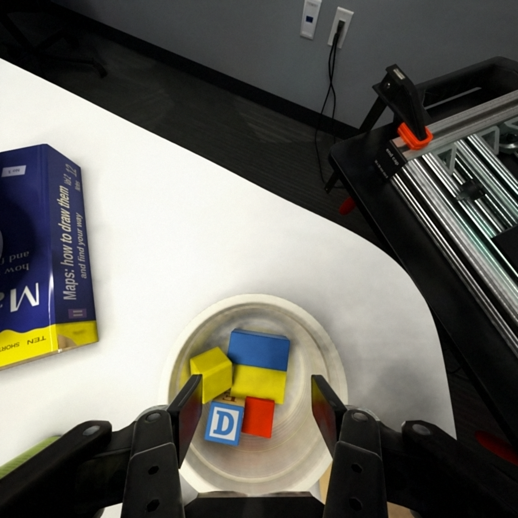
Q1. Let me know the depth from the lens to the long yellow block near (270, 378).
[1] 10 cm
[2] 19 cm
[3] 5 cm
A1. 2

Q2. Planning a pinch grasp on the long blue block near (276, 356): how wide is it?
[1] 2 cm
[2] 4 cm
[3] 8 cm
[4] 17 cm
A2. 2

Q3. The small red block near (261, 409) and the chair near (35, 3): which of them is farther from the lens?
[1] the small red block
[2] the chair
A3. 2

